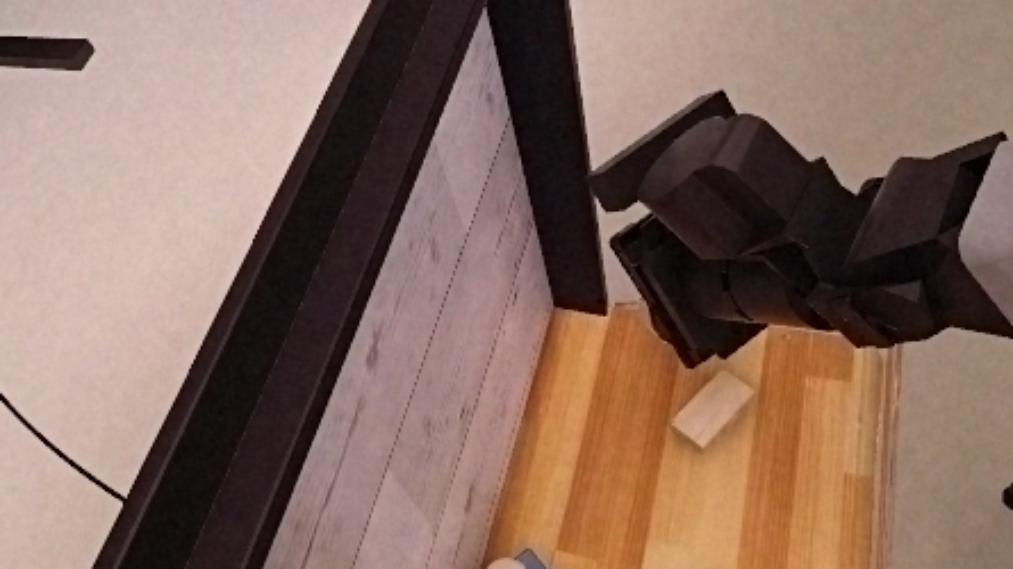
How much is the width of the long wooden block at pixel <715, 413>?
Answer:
roughly 3.0 centimetres
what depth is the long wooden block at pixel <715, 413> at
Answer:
The long wooden block at pixel <715, 413> sits about 61.5 centimetres away.
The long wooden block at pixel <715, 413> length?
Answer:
That's around 6.2 centimetres.
